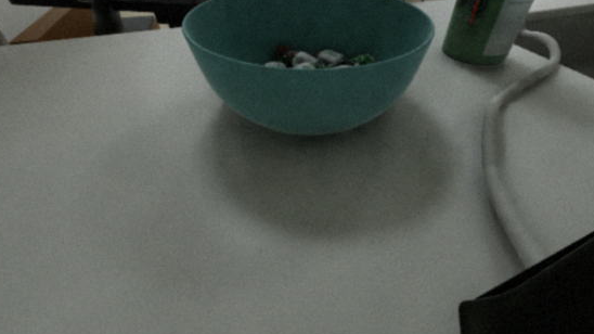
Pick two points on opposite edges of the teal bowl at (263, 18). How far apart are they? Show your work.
True size ≈ 12.9 cm
Edge pixels: (196, 60), (422, 60)
Size in the image = 422 − 196 = 226 px
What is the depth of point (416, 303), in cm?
12.2
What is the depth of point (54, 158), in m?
0.184
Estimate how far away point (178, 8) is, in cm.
53.1
